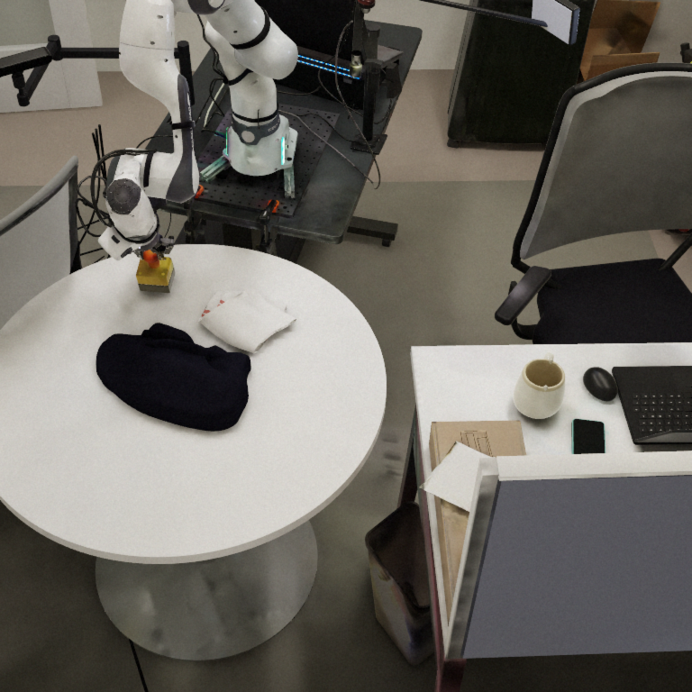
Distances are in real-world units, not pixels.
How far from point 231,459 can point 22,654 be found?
3.075ft

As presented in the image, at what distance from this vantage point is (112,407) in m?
2.219

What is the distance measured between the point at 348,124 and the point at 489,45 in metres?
1.202

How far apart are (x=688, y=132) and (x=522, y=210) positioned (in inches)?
48.23

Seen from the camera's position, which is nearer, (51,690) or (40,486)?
(40,486)

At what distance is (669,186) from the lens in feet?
9.160

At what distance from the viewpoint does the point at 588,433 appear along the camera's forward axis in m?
2.186

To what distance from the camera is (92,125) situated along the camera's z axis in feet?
13.793

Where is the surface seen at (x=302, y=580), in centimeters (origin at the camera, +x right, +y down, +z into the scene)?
(-11.7, 63.0, 276.4)

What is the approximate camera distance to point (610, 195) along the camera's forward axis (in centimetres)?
277.2

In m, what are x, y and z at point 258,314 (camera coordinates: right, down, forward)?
(-0.202, -0.073, 2.364)

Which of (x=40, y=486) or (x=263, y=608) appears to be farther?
(x=263, y=608)

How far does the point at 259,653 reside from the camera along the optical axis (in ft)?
8.631

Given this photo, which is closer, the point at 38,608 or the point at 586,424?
the point at 586,424

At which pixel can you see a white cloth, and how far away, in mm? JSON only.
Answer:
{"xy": [235, 318], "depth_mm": 2338}

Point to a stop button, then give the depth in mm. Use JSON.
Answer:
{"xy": [149, 267], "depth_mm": 2435}

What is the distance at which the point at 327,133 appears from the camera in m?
2.808

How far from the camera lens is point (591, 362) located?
2341 millimetres

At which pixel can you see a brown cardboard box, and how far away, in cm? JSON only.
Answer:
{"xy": [498, 441], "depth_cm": 207.7}

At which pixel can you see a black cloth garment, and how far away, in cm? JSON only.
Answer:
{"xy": [160, 386], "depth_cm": 217.7}

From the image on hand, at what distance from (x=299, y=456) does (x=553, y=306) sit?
3.387 ft
